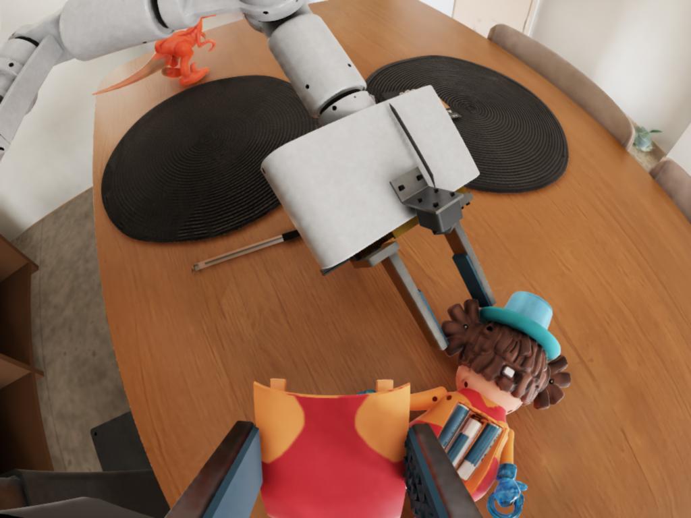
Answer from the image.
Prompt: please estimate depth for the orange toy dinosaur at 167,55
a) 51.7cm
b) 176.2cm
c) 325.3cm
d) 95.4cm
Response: a) 51.7cm

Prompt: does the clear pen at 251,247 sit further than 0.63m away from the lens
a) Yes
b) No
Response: b) No

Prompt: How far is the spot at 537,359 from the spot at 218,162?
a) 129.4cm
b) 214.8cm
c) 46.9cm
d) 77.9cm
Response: c) 46.9cm

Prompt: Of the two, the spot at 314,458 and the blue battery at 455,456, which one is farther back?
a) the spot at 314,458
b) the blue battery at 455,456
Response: b) the blue battery at 455,456

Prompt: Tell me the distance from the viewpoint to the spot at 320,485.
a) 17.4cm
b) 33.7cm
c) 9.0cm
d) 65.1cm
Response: c) 9.0cm

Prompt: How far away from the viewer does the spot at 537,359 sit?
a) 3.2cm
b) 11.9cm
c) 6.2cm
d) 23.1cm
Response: d) 23.1cm

